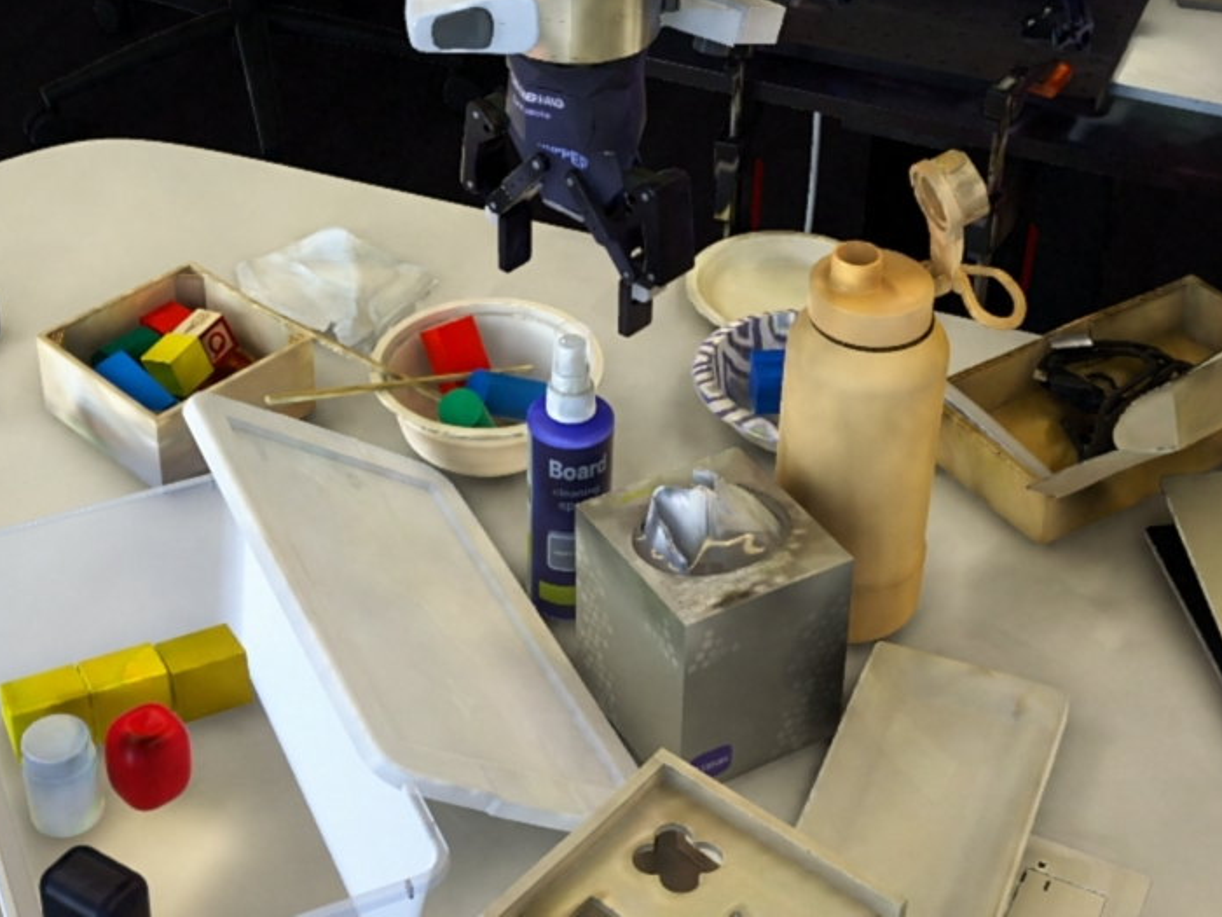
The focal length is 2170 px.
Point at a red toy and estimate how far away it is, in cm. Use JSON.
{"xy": [159, 751], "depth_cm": 114.1}
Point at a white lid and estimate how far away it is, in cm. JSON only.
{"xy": [372, 533], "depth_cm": 126.1}
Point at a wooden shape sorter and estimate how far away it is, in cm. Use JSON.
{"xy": [753, 825], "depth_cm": 98.6}
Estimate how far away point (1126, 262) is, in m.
3.01
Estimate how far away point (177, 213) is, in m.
1.68
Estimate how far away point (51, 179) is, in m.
1.72
